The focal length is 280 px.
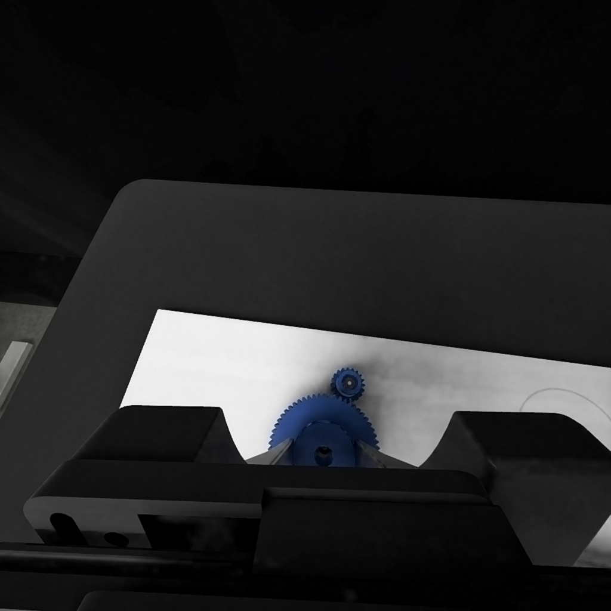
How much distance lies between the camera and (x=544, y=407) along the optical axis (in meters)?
0.18

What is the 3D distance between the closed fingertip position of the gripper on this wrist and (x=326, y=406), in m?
0.02

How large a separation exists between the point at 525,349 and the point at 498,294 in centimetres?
4.6

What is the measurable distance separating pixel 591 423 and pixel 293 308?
0.21m

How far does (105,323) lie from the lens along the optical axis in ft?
0.74

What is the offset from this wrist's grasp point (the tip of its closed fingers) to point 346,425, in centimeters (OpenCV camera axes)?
(1.5, -0.7, 0.9)

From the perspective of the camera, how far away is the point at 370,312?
0.724ft

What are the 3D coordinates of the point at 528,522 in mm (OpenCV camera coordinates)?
(34, 34, 43)

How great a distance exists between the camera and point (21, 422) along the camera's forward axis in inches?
7.78

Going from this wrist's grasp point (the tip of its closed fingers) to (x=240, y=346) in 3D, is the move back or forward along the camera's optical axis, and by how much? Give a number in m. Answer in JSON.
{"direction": "forward", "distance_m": 0.058}

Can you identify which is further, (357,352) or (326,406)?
(357,352)

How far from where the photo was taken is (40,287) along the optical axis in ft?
4.06

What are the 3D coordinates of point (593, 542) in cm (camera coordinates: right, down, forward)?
(16.0, 13.1, 15.4)

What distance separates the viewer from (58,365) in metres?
0.21

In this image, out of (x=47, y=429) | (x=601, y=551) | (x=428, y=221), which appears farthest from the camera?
(x=428, y=221)

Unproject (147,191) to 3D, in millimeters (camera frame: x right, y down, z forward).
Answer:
(-161, -116, 283)

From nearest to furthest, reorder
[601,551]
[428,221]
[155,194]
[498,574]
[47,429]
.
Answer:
[498,574] → [601,551] → [47,429] → [428,221] → [155,194]

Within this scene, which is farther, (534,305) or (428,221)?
(428,221)

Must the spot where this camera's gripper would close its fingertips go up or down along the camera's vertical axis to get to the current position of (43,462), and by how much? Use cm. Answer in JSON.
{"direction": "down", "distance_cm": 3.1}

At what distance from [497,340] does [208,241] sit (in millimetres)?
252

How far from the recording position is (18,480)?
183mm

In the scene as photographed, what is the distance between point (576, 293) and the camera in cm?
22.0

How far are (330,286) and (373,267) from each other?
0.134 feet

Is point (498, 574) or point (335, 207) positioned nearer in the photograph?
point (498, 574)

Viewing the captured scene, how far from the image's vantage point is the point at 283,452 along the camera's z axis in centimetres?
11.1

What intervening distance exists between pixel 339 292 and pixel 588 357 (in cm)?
18.5

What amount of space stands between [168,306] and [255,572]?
23.0 cm
